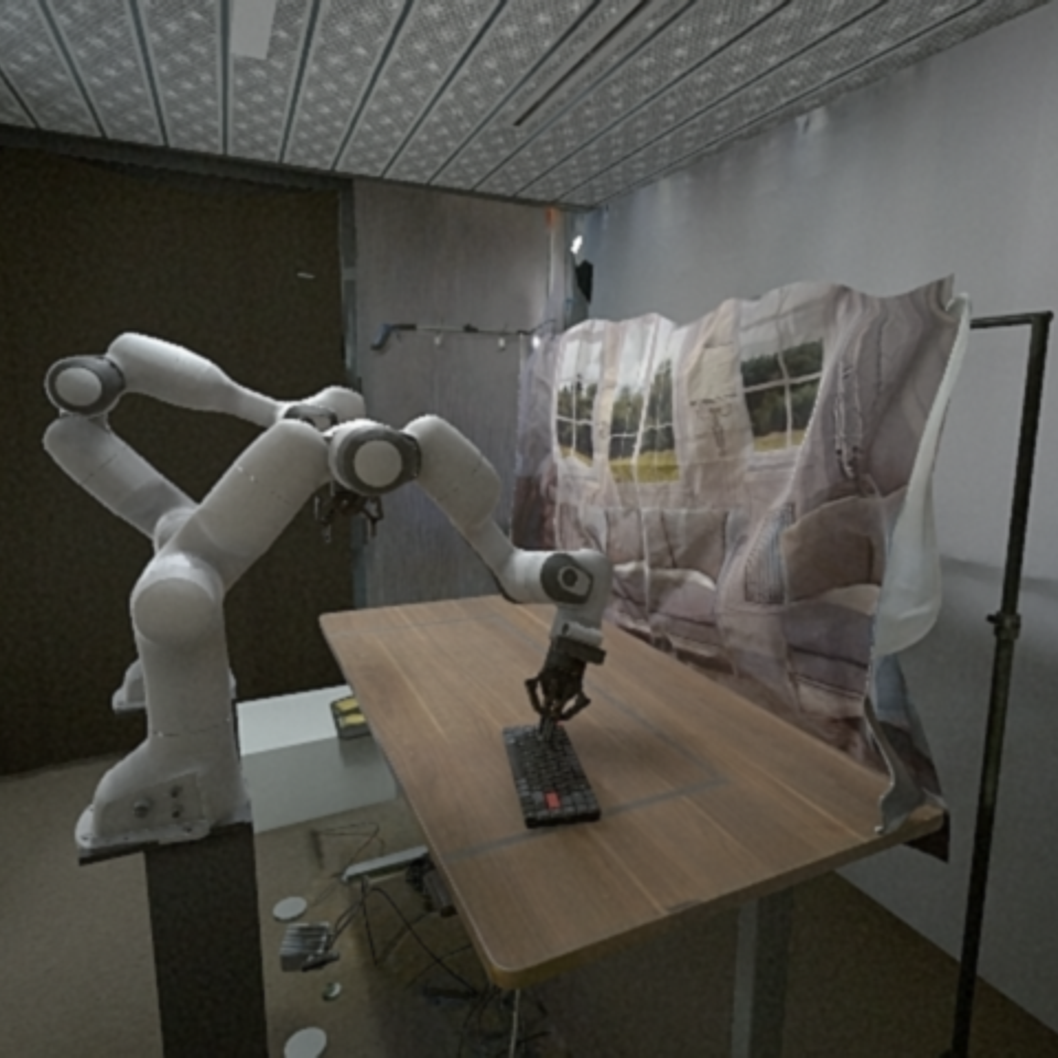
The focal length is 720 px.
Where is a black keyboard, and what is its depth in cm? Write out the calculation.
Location: (567, 785)
Edge pixels: (513, 784), (581, 767)
Apparent size = √((581 − 513)² + (784 − 767)²) = 70 px
True size ≈ 11.7 cm
Depth = focal length × true size ÷ apparent size = 720 × 11.7 ÷ 70 = 120.3 cm
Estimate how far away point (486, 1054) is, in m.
1.64
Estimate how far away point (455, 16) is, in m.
1.78
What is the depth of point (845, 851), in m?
1.01
